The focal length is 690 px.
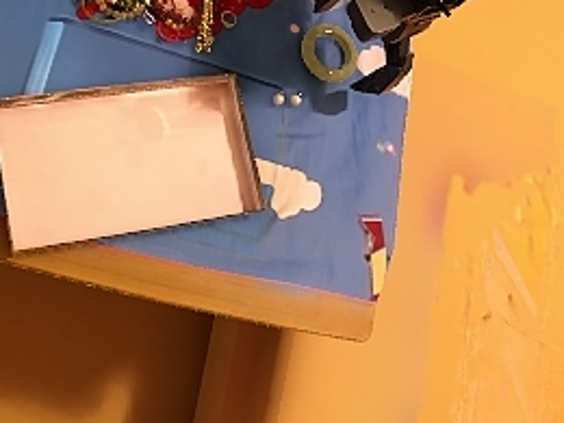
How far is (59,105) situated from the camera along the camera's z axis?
0.769m

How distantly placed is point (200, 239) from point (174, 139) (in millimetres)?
124

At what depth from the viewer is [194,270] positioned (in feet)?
2.647

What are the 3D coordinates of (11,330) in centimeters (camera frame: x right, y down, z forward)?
(-50.1, 23.6, 122.2)

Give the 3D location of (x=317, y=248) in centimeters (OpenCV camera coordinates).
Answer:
(4.5, 4.7, 87.4)

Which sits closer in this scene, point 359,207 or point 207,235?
point 207,235

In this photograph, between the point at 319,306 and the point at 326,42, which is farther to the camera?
the point at 326,42

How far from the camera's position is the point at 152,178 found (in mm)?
801

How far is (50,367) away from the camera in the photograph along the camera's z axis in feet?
4.071

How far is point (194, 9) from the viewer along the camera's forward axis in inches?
33.78

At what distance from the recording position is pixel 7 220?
2.315 ft

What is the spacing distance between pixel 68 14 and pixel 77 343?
703 millimetres

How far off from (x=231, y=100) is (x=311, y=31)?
0.507ft

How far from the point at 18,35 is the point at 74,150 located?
15.8 centimetres

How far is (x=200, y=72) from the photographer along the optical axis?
0.848 metres

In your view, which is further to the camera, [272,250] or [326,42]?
[326,42]

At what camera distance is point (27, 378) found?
4.001ft
